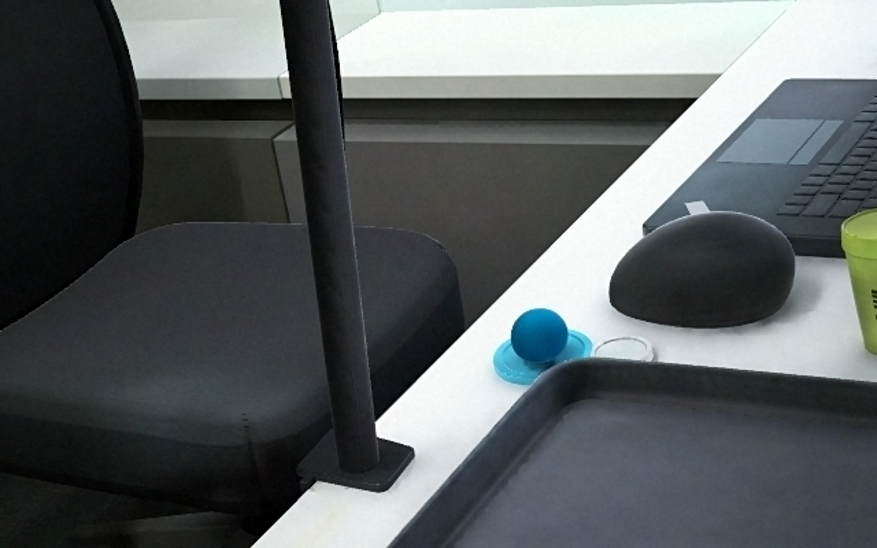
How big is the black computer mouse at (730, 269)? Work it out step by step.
Actual span ~ 12.0 cm
Opposite edges: (615, 269), (794, 269)
Span in pixels = 794 - 615 = 179 px
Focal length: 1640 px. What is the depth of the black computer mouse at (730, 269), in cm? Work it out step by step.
Depth = focal length * actual span / span in pixels = 1640 * 12.0 / 179 = 109.9 cm
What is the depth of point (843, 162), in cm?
125.9
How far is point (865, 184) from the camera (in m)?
1.209
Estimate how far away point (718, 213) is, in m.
1.103
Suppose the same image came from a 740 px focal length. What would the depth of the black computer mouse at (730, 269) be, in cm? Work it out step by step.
Depth = focal length * actual span / span in pixels = 740 * 12.0 / 179 = 49.6 cm
